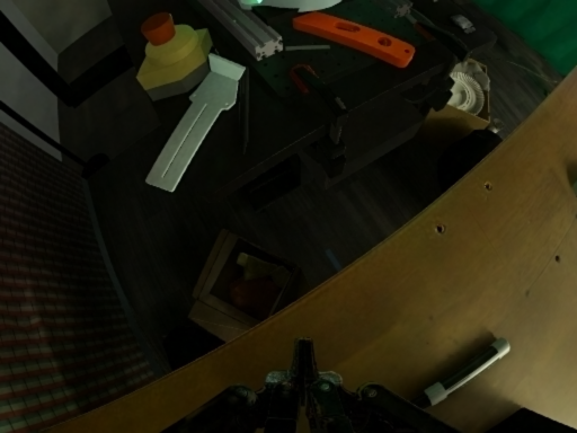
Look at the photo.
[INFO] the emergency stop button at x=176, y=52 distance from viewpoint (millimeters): 267
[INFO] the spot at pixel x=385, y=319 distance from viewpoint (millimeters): 213
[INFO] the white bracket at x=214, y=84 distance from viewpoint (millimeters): 321
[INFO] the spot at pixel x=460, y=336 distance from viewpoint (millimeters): 203
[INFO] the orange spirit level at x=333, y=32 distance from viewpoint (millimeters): 304
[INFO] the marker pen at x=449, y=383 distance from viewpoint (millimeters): 179
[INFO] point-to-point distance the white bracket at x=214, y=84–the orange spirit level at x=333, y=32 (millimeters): 168
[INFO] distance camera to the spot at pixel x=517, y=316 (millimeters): 201
